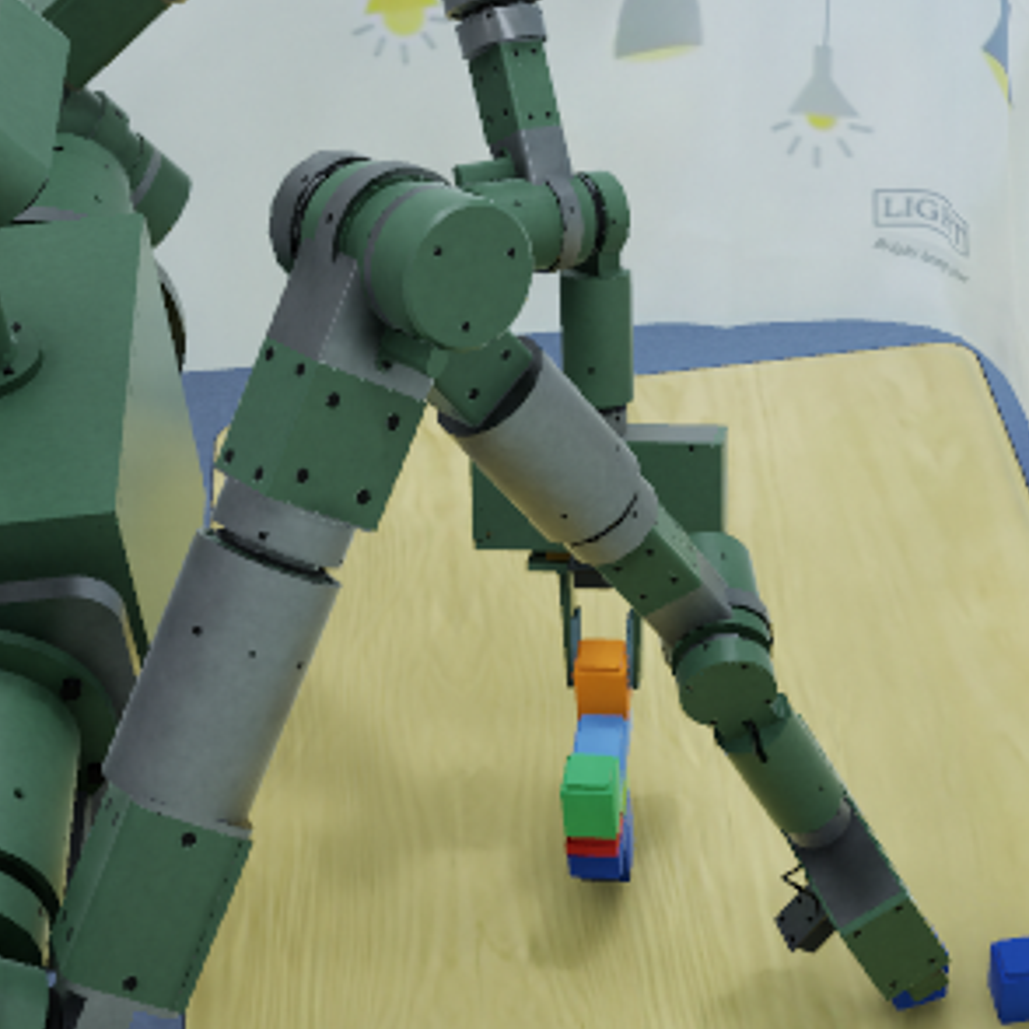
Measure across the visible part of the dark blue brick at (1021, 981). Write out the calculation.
True span ≈ 5.2 cm
Opposite edges: (1016, 938), (1027, 1021)
Apparent span = √((1027 - 1016)² + (1021 - 938)²) = 84 px
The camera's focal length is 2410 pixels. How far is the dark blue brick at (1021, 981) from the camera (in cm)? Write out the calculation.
Distance from the camera = focal length × true span / apparent span = 2410 × 5.2 / 84 = 149.2 cm
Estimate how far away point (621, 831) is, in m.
1.490
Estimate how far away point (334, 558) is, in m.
1.019
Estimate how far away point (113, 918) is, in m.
1.016
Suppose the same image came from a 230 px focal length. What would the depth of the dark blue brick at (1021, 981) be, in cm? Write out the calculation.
Distance from the camera = focal length × true span / apparent span = 230 × 5.2 / 84 = 14.2 cm
